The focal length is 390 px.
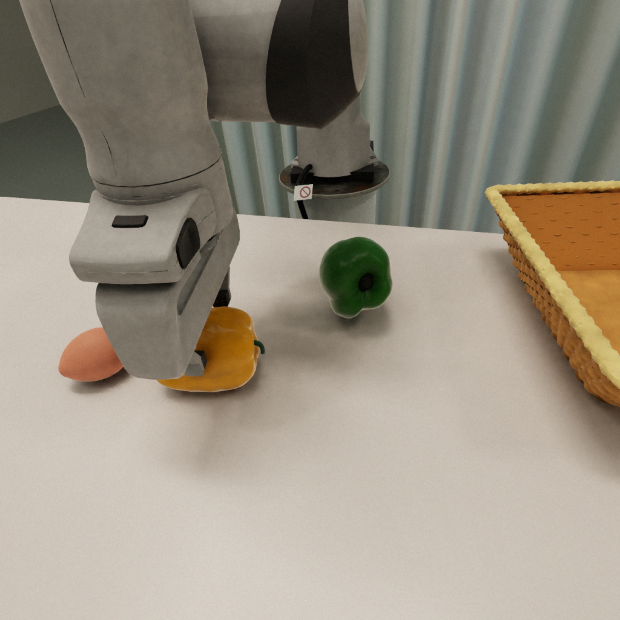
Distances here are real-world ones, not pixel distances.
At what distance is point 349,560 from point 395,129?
178.9 centimetres

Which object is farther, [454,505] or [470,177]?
[470,177]

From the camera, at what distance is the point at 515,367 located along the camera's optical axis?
38.7 cm

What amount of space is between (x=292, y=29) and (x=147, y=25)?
8.5 cm

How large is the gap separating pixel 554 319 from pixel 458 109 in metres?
1.53

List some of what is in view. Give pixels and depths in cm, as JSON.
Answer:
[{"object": "green pepper", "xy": [354, 259], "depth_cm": 39.7}]

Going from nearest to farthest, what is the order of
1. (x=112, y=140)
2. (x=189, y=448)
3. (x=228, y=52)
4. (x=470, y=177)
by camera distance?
(x=112, y=140)
(x=228, y=52)
(x=189, y=448)
(x=470, y=177)

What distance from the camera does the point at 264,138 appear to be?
6.255ft

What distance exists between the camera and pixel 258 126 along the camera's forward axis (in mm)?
1862

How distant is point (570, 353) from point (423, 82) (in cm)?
152.8

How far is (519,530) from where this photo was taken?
0.27 meters

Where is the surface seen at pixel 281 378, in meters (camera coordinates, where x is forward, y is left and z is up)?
(0.397, 0.029, -0.070)

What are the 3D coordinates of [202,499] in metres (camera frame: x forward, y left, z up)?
(0.307, 0.084, -0.148)

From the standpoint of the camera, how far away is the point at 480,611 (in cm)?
24.1

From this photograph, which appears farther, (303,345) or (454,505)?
(303,345)

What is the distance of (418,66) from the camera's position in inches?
59.55

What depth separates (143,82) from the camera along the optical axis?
0.676ft

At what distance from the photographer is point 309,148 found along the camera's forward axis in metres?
0.79
